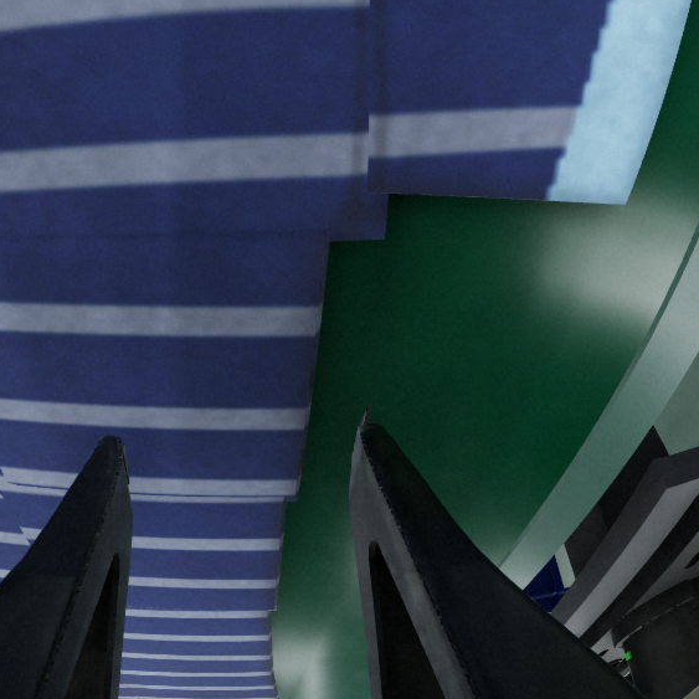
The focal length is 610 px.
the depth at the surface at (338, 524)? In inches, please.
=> 6.7 in
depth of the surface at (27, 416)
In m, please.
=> 0.118 m
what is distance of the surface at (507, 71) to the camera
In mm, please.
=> 82 mm
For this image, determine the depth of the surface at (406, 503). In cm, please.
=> 8.5 cm
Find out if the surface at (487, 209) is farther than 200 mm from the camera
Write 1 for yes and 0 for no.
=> 0
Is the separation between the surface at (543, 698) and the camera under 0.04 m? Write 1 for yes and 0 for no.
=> 0
